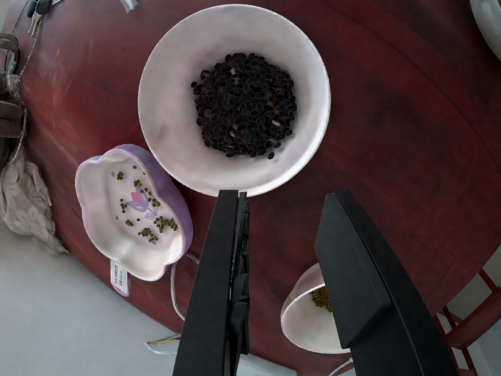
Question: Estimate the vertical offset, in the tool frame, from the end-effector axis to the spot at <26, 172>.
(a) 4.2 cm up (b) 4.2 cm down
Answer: (b) 4.2 cm down

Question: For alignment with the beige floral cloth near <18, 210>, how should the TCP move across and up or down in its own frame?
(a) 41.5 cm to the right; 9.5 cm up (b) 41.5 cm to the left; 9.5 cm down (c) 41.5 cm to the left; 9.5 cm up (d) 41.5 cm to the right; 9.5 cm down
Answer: (b) 41.5 cm to the left; 9.5 cm down

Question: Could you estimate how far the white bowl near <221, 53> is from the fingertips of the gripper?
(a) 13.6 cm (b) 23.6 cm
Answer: (a) 13.6 cm

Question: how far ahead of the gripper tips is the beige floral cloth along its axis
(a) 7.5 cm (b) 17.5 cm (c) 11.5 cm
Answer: (c) 11.5 cm

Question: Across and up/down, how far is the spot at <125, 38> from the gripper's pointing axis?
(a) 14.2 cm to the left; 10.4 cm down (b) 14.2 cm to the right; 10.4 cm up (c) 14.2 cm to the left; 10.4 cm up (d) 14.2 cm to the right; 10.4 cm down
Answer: (c) 14.2 cm to the left; 10.4 cm up

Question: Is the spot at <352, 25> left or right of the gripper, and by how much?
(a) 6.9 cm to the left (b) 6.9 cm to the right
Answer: (b) 6.9 cm to the right

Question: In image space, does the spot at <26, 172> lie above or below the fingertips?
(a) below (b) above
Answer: (b) above

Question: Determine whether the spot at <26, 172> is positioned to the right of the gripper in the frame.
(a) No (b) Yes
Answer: (a) No

